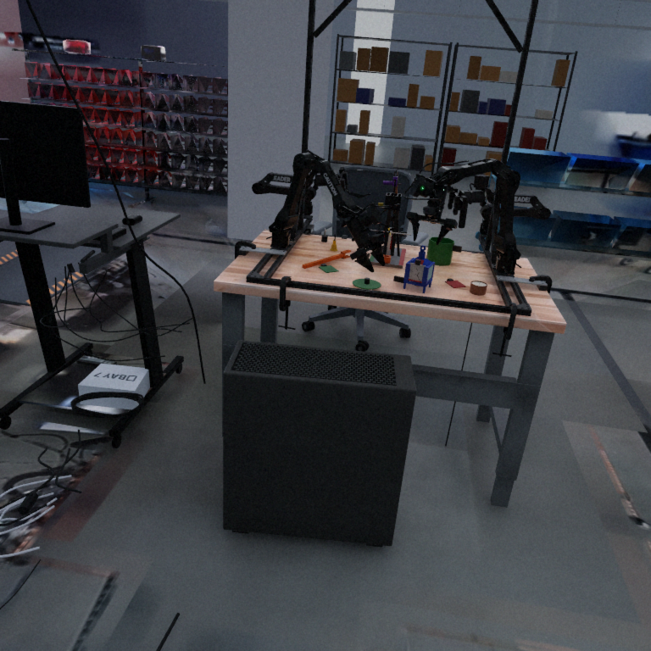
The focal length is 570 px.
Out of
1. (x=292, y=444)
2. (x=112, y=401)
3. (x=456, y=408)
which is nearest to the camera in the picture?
(x=292, y=444)

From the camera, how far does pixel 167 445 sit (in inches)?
98.18

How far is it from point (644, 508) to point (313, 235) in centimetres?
183.7

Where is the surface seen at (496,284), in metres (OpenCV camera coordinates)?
(0.664, -0.160, 2.214)

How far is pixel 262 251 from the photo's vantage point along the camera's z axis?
2.299m

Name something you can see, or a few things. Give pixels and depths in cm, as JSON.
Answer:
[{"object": "lantern", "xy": [422, 254], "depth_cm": 204.4}]

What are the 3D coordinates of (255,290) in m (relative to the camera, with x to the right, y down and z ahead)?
(-0.247, -0.124, 2.009)

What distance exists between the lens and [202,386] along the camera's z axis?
296.8 centimetres

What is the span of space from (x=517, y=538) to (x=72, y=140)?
2156mm

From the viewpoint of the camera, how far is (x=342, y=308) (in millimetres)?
3675

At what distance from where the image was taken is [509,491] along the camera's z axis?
7.394 feet

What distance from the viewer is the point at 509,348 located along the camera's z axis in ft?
12.016

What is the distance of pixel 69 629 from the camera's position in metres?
1.670

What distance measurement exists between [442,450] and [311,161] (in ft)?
4.616

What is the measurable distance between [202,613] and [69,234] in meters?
1.371

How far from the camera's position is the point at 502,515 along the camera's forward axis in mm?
2243

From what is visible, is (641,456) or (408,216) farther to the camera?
(641,456)

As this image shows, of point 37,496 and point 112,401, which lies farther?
point 112,401
